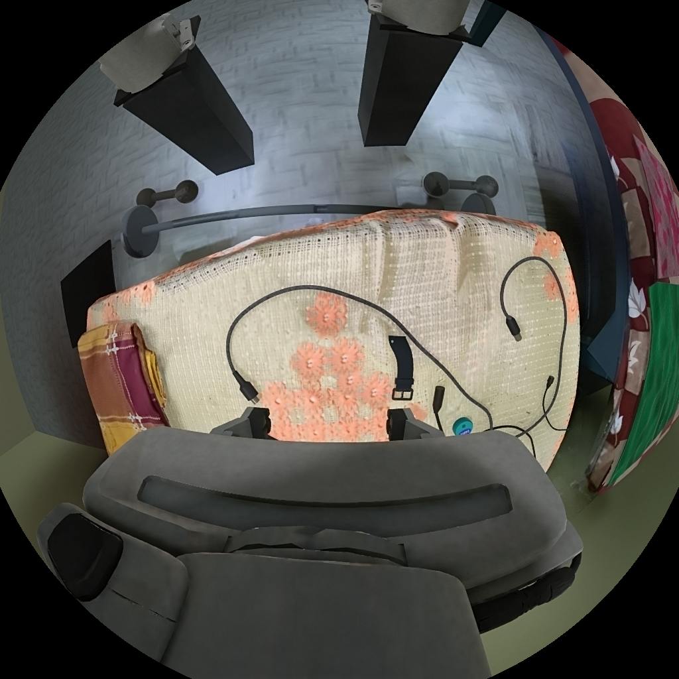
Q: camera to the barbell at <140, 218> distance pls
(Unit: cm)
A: 58.8 cm, roughly.
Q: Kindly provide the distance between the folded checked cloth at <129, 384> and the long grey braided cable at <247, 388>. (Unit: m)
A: Estimated: 0.207 m.
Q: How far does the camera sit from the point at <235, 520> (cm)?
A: It's 6.5 cm away.
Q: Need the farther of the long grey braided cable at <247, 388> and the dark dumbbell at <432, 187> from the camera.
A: I'd go with the dark dumbbell.
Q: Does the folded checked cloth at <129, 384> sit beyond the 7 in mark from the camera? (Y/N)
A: Y
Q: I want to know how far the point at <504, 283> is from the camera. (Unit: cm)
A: I'd say 28.2 cm.
